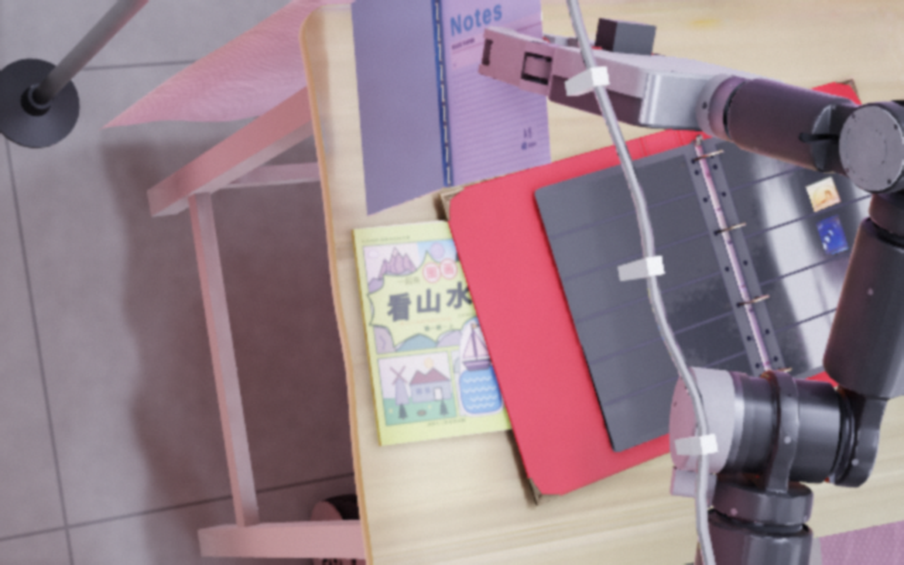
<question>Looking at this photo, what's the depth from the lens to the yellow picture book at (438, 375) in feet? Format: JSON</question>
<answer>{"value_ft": 6}</answer>
